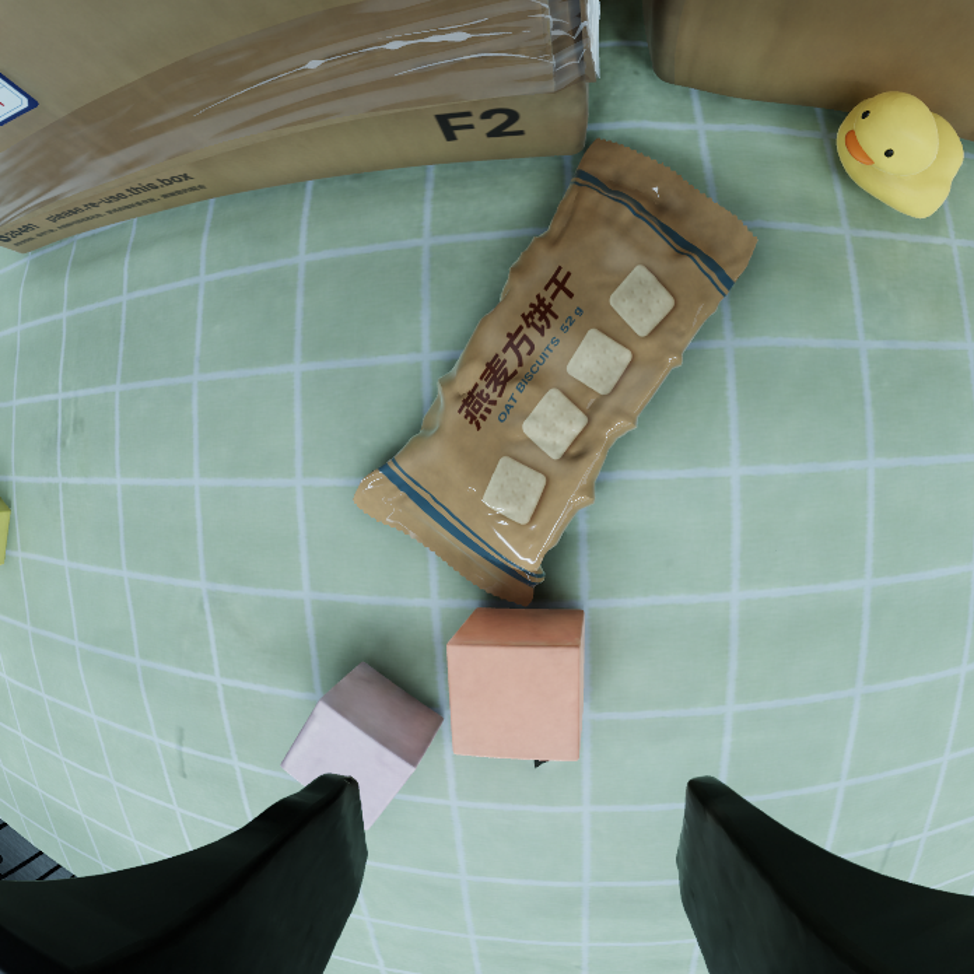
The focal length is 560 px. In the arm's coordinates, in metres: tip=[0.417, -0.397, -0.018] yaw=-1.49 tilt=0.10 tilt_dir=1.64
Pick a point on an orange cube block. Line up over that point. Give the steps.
Orange cube block: at (539, 673)
Spot straight below the gripper: (545, 709)
Error right in the picture: about -0.001 m
Error up in the picture: about 0.010 m
Picture right, in the arm's axes = (cos(yaw), sin(yaw)) = (cos(-1.49), sin(-1.49)) = (0.081, -0.997)
Picture up, in the arm's axes = (-sin(yaw), cos(yaw)) = (0.997, 0.081)
Move = error right * picture right + error up * picture up = -0.001 * (0.081, -0.997) + 0.010 * (0.997, 0.081) = (0.010, 0.002) m
New position = tip + move = (0.417, -0.397) + (0.010, 0.002) = (0.427, -0.395) m
Distance to move = sqrt(0.010^2 + 0.002^2) = 0.010 m
Lined up to begin with (within 0.02 m)? 0.010 < 0.02, so yes
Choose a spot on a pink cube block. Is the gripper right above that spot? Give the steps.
Pink cube block: at (358, 739)
Spot straight below the gripper: (545, 709)
Error right in the picture: about -0.054 m
Error up in the picture: about -0.017 m
Picture right, in the arm's axes = (cos(yaw), sin(yaw)) = (cos(-1.49), sin(-1.49)) = (0.081, -0.997)
Picture up, in the arm's axes = (-sin(yaw), cos(yaw)) = (0.997, 0.081)
Move = error right * picture right + error up * picture up = -0.054 * (0.081, -0.997) + (-0.017) * (0.997, 0.081) = (-0.021, 0.052) m
New position = tip + move = (0.417, -0.397) + (-0.021, 0.052) = (0.396, -0.345) m
Distance to move = sqrt((-0.021)^2 + 0.052^2) = 0.056 m
Lined up (within 0.02 m)? 0.056 >= 0.02, so no
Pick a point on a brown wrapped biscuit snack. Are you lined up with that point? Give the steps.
Brown wrapped biscuit snack: at (599, 249)
Spot straight below the gripper: (545, 709)
Error right in the picture: about 0.014 m
Error up in the picture: about 0.123 m
Picture right, in the arm's axes = (cos(yaw), sin(yaw)) = (cos(-1.49), sin(-1.49)) = (0.081, -0.997)
Picture up, in the arm's axes = (-sin(yaw), cos(yaw)) = (0.997, 0.081)
Move = error right * picture right + error up * picture up = 0.014 * (0.081, -0.997) + 0.123 * (0.997, 0.081) = (0.124, -0.004) m
New position = tip + move = (0.417, -0.397) + (0.124, -0.004) = (0.541, -0.401) m
Distance to move = sqrt(0.124^2 + (-0.004)^2) = 0.124 m
Lined up (within 0.02 m)? 0.124 >= 0.02, so no
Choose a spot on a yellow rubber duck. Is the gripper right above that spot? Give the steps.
Yellow rubber duck: at (896, 128)
Spot straight below the gripper: (545, 709)
Error right in the picture: about 0.105 m
Error up in the picture: about 0.160 m
Picture right, in the arm's axes = (cos(yaw), sin(yaw)) = (cos(-1.49), sin(-1.49)) = (0.081, -0.997)
Picture up, in the arm's axes = (-sin(yaw), cos(yaw)) = (0.997, 0.081)
Move = error right * picture right + error up * picture up = 0.105 * (0.081, -0.997) + 0.160 * (0.997, 0.081) = (0.168, -0.092) m
New position = tip + move = (0.417, -0.397) + (0.168, -0.092) = (0.585, -0.489) m
Distance to move = sqrt(0.168^2 + (-0.092)^2) = 0.192 m
Lined up (within 0.02 m)? 0.192 >= 0.02, so no
